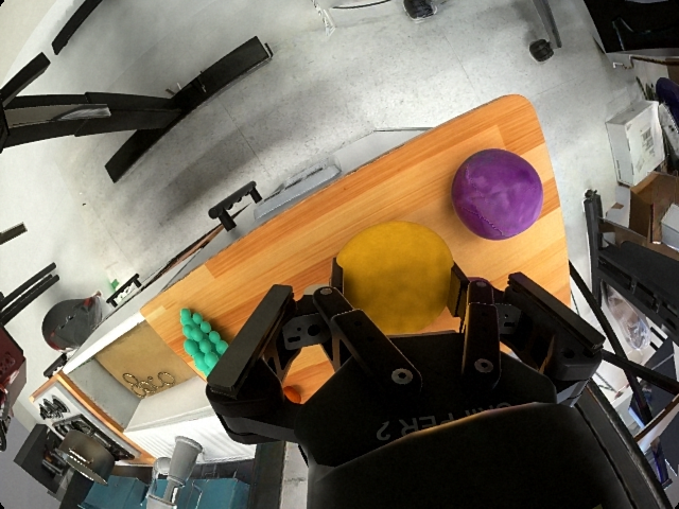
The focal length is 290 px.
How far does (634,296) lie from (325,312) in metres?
1.189

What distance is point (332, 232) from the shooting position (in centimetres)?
20.9

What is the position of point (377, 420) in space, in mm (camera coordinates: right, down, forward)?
(10, 43, 67)

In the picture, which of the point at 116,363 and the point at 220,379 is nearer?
the point at 220,379

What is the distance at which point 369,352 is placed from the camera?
8.3cm

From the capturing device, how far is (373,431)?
0.064 meters

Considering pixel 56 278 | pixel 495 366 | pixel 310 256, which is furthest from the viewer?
pixel 56 278

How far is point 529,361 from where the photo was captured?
4.01 inches

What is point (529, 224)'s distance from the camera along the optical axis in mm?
159

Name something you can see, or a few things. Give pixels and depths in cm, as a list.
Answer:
- steel pot (102, 462): 30.2 cm
- teal bumpy toy (205, 357): 21.5 cm

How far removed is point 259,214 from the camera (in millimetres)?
312

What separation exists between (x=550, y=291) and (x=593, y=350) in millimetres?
204

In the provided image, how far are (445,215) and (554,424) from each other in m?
0.185

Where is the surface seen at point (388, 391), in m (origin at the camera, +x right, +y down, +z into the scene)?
(0.013, 0.036, 0.070)

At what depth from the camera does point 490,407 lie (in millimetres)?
66

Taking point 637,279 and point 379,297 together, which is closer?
point 379,297

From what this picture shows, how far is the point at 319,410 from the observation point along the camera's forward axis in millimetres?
71

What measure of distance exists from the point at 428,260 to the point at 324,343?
64 millimetres
